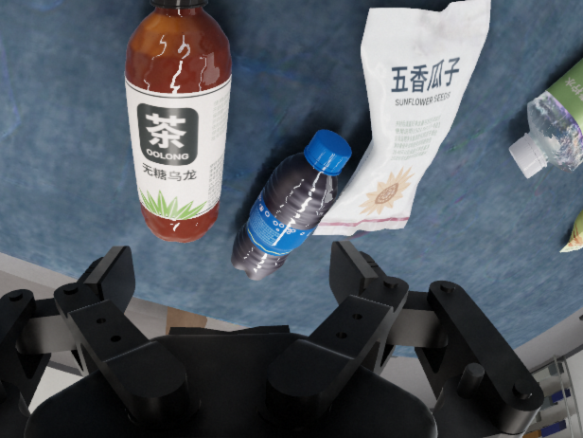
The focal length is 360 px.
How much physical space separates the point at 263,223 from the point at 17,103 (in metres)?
0.239

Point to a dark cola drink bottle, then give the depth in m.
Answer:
[296, 183], 0.261 m

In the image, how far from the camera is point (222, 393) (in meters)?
0.064

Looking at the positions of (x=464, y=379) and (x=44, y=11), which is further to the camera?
(x=44, y=11)

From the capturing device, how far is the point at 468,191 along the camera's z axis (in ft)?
1.123

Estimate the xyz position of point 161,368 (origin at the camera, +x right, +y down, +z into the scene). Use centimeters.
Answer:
(-2.3, 2.8, 5.8)

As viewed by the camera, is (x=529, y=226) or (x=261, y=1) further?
(x=529, y=226)

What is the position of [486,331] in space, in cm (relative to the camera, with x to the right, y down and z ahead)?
(5.4, 2.9, 8.3)

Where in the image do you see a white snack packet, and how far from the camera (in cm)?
(420, 95), 21.1 cm

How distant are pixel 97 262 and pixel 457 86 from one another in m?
0.242

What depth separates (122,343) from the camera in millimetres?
67

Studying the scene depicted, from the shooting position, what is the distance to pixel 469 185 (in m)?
0.335

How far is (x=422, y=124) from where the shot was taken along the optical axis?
0.225m

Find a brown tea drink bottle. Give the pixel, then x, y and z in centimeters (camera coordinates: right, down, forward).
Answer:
[180,170], at (-7.0, -3.1, 21.6)

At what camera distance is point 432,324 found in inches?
4.11

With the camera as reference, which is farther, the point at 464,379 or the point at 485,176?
the point at 485,176

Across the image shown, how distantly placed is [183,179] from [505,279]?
19.91 inches

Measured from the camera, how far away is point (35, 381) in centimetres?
7.9

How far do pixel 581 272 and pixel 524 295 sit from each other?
0.433 feet

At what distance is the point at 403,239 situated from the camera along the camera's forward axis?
1.294 feet
